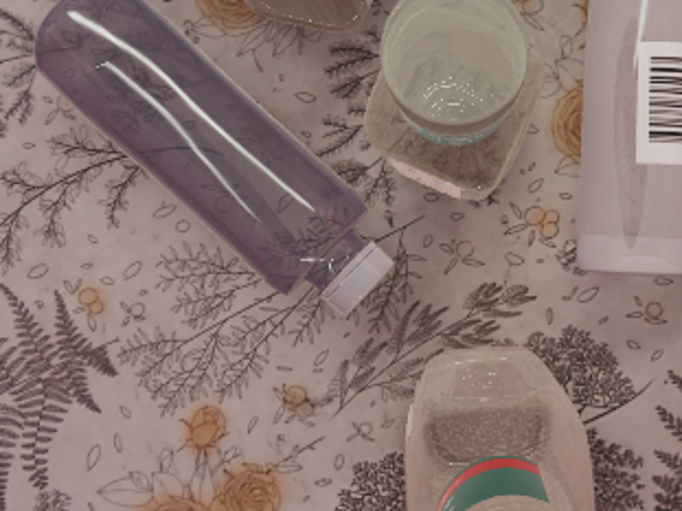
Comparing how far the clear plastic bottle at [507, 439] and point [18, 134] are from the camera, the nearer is the clear plastic bottle at [507, 439].
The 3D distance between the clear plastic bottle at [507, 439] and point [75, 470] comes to 24.7 centimeters.
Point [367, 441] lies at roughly 36.9 centimeters from the camera.
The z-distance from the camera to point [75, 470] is 39.1 centimeters.
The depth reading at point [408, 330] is 36.5 centimeters.
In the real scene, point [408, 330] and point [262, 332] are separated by 7.0 centimeters, point to point.
